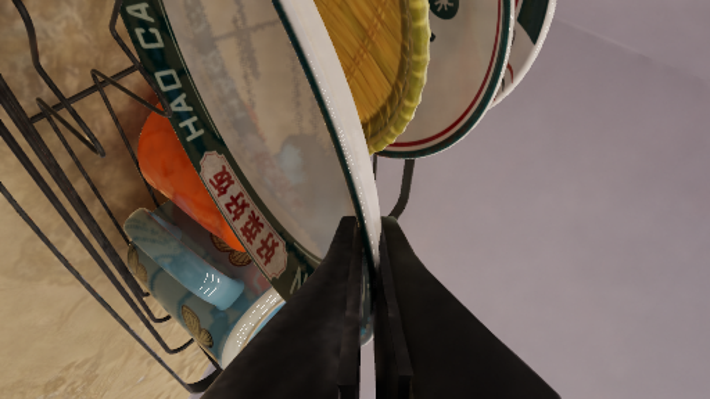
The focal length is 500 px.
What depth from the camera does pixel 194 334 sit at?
329 mm

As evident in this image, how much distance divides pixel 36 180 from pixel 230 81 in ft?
0.32

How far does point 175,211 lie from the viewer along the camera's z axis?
0.35m

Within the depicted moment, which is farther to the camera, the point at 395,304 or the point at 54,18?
the point at 54,18

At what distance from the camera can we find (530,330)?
492 millimetres

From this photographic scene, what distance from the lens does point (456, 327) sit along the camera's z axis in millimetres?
90

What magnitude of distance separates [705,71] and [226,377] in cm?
51.5

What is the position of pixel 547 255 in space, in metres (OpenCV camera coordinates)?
(0.191, 0.056, 0.495)

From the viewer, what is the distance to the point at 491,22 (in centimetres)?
19.5

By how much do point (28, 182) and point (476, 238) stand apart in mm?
399

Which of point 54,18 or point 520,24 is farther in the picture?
point 54,18

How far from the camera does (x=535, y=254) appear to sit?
499 millimetres

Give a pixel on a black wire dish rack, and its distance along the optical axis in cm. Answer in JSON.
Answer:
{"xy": [81, 211], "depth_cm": 27.4}

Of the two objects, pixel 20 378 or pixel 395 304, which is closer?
pixel 395 304

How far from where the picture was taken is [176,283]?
0.33m

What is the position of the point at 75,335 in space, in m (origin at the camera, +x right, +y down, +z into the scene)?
(-0.228, 0.111, 0.405)

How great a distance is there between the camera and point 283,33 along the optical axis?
0.463ft

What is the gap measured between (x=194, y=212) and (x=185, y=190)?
0.049ft
